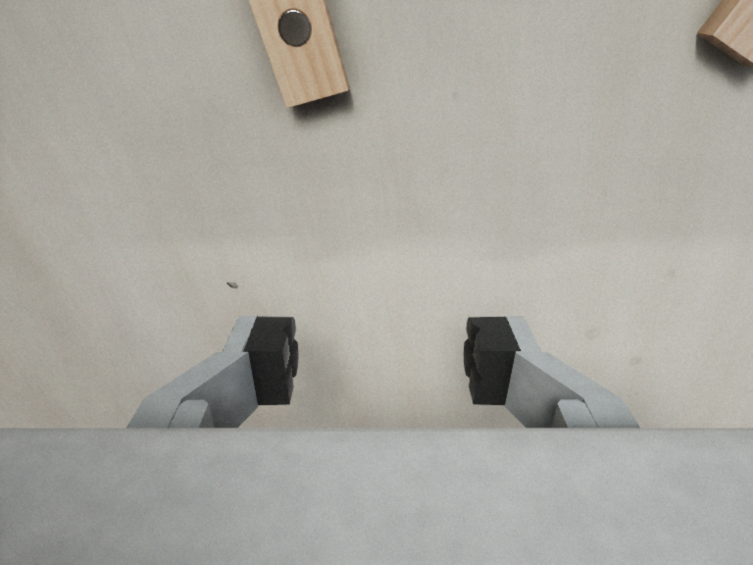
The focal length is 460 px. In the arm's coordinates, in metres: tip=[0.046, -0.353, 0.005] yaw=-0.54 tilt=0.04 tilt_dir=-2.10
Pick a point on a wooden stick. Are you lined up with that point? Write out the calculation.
Wooden stick: pixel (304, 74)
Going straight down, the gripper lands at: (380, 267)
Gap right in the image ≈ -0.020 m
Gap up in the image ≈ 0.063 m
Image right, in the arm's axes = (cos(yaw), sin(yaw)) = (cos(-0.54), sin(-0.54)) = (0.858, -0.514)
Image up, in the arm's axes = (-sin(yaw), cos(yaw)) = (0.514, 0.858)
Move = gap right × image right + gap up × image up = -0.020 × (0.858, -0.514) + 0.063 × (0.514, 0.858) = (0.015, 0.064) m
Goal = tip + move = (0.046, -0.353) + (0.015, 0.064) = (0.061, -0.289) m
Length of the move = √(0.015² + 0.064²) = 0.066 m
Lined up (within 0.02 m)? 0.066 ≥ 0.02, so no
